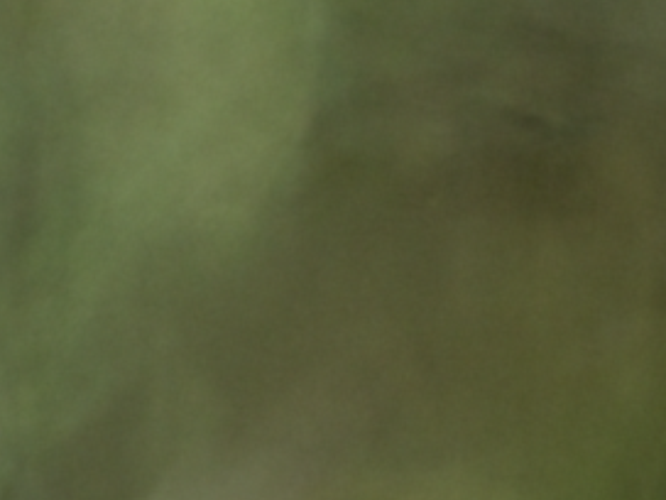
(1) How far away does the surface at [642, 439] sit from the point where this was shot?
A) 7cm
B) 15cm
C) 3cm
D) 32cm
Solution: B) 15cm
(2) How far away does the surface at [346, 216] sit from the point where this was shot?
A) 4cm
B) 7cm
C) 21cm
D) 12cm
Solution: D) 12cm
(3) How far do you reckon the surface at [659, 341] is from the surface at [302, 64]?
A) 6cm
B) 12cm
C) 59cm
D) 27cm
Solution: A) 6cm
